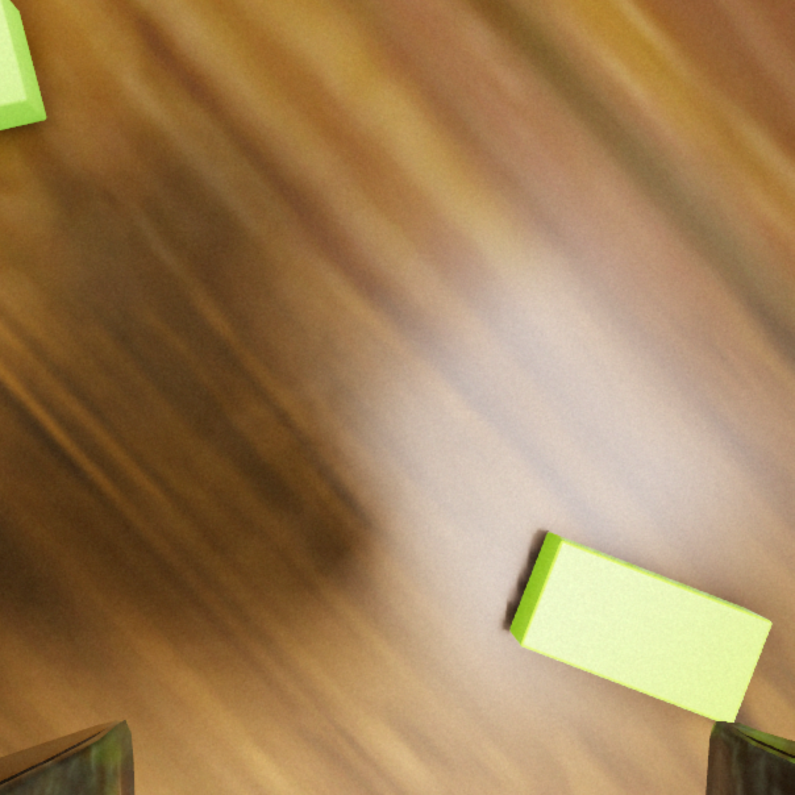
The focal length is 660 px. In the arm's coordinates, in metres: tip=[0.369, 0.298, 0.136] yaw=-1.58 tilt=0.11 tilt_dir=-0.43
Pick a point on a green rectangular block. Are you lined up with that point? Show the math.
Green rectangular block: at (624, 631)
Spot straight below the gripper: (373, 565)
Error right in the image: about 0.059 m
Error up in the image: about -0.013 m
Image right, in the arm's axes = (cos(yaw), sin(yaw)) = (cos(-1.58), sin(-1.58)) = (-0.009, -1.000)
Image up, in the arm's axes = (-sin(yaw), cos(yaw)) = (1.000, -0.009)
Move = error right * image right + error up * image up = 0.059 * (-0.009, -1.000) + (-0.013) * (1.000, -0.009) = (-0.014, -0.059) m
Target = tip + move = (0.369, 0.298) + (-0.014, -0.059) = (0.355, 0.239) m
Length of the move = sqrt((-0.014)^2 + (-0.059)^2) = 0.061 m
Lined up (within 0.02 m)? 0.061 >= 0.02, so no
